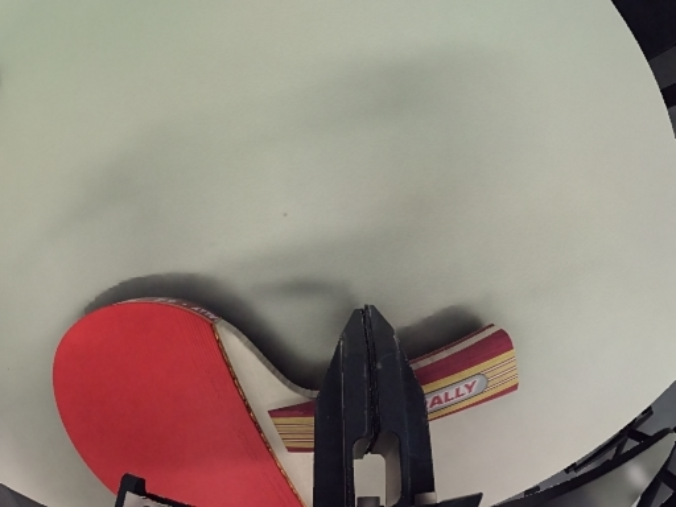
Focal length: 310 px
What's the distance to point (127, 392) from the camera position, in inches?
About 4.4 in from the camera.
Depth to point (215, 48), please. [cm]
12.1 cm from the camera.
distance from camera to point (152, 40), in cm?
I'd say 12.1 cm.
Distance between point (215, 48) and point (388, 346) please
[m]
approx 0.155 m
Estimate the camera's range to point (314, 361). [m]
Maybe 0.126 m.
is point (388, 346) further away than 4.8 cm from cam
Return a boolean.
True
